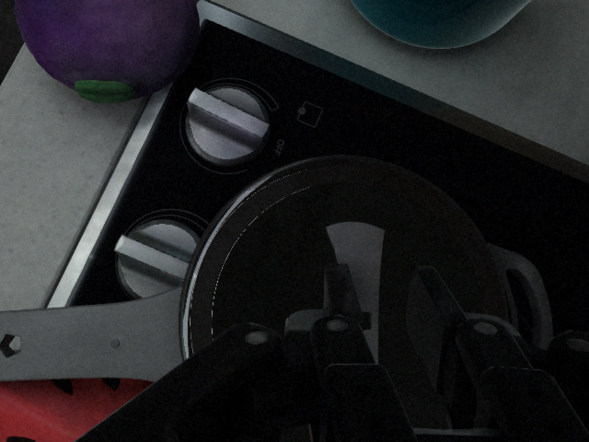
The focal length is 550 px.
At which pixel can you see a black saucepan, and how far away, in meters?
[101, 337], 0.184 meters

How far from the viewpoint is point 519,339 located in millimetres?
133

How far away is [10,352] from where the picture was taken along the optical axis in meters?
0.18

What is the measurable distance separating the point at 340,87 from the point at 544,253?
0.14 m

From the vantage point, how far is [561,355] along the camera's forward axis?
0.12 metres

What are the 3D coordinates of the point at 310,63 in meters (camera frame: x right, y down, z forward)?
(0.008, -0.082, 0.288)

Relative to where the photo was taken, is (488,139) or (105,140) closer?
(105,140)

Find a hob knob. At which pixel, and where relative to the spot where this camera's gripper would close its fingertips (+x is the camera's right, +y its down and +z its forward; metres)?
[217, 135], offset (-0.063, -0.064, 0.096)

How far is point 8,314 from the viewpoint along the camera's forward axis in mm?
181

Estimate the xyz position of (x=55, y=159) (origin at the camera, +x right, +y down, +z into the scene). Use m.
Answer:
(-0.119, -0.030, 0.267)

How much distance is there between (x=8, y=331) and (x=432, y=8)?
22.2 cm

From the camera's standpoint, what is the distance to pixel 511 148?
0.971 feet

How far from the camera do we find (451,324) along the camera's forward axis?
0.13m

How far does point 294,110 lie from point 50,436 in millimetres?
184

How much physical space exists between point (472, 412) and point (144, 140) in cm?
20.2

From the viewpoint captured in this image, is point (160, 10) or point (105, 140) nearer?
point (160, 10)

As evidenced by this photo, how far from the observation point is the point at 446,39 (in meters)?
0.28

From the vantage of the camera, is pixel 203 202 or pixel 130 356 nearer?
pixel 130 356

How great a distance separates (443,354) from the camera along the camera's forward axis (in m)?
0.14
